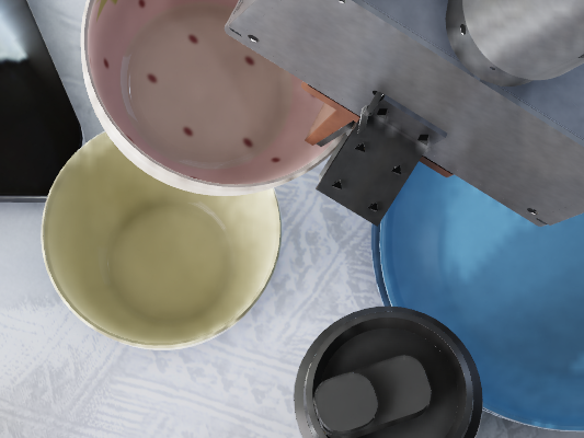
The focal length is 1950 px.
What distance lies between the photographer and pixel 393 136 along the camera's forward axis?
0.715 meters

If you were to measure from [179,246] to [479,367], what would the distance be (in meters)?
0.170

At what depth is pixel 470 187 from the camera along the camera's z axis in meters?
1.027

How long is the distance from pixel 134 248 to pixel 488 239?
186mm

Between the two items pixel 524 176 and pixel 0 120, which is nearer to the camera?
pixel 524 176

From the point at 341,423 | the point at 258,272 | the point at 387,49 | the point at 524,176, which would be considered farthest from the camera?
the point at 258,272

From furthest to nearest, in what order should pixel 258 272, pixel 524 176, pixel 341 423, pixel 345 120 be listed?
pixel 258 272, pixel 341 423, pixel 345 120, pixel 524 176

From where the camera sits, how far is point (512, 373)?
993 mm

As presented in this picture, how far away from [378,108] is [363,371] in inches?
6.95

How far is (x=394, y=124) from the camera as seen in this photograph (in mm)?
711

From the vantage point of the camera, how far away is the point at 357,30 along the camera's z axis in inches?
25.96

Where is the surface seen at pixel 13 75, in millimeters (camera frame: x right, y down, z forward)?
(-149, -77, 1046)

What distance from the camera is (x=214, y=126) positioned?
83.9cm

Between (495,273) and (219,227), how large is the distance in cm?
14.7

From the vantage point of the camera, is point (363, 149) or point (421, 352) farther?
point (421, 352)

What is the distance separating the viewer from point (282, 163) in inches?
32.54

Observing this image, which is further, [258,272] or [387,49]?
[258,272]

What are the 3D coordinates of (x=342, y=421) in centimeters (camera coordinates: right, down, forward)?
(2.2, 8.6, 83.5)

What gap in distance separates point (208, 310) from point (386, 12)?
0.397m

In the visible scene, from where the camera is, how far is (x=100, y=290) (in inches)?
39.92

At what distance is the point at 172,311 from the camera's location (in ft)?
3.342

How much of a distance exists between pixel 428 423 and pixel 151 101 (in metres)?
0.185

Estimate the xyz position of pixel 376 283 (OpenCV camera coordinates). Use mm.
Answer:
(43, 33, 1004)
